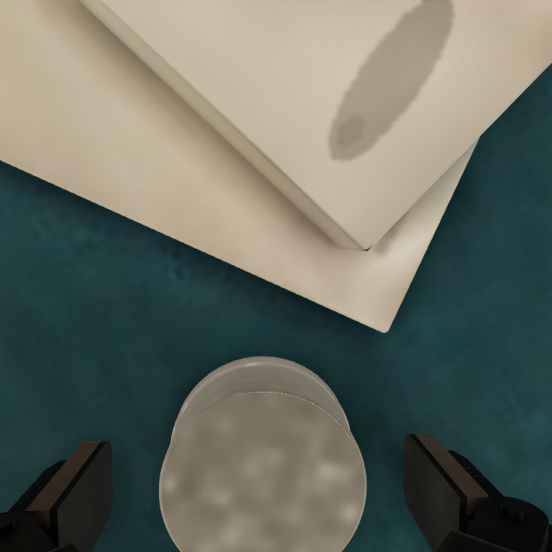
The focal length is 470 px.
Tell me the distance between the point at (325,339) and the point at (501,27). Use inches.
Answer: 4.0 in
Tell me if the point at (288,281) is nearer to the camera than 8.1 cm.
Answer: no
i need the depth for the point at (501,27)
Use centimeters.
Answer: 10.1 cm
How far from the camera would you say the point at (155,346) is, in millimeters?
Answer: 158 mm
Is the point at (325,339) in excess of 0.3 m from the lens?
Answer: no
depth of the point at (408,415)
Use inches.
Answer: 6.5 in
